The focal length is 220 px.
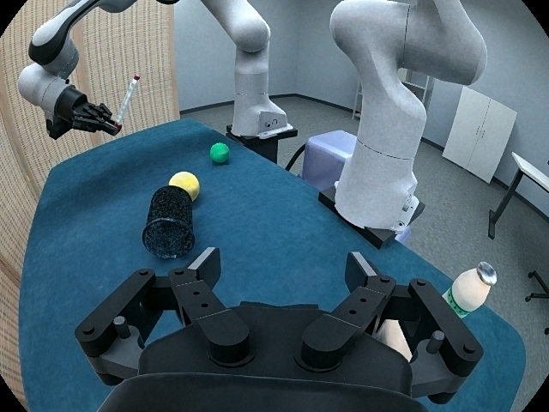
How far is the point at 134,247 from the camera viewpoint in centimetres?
33.7

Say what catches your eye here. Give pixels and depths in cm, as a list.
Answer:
- black mesh pen cup [177, 211]: 30.9 cm

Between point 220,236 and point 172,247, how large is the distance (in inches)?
3.42

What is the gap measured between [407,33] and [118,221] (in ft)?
1.957

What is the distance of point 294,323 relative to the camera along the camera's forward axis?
0.069 metres

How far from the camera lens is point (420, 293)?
0.078m

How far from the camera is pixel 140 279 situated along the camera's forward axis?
8.8 centimetres

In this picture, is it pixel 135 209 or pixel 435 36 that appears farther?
pixel 135 209

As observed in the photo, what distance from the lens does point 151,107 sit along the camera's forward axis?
1117mm

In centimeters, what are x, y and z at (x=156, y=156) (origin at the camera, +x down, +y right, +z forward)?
(-15.5, -37.1, 61.8)

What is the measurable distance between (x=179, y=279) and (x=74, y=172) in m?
0.812

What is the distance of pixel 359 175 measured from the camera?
1.163 ft

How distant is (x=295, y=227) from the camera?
0.400 m

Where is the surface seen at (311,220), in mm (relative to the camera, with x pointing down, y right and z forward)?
(27, 71, 418)

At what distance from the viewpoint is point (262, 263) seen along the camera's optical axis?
335mm

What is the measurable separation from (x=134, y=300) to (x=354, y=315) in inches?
3.34

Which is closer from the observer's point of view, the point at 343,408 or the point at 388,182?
the point at 343,408

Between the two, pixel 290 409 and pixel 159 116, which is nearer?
pixel 290 409
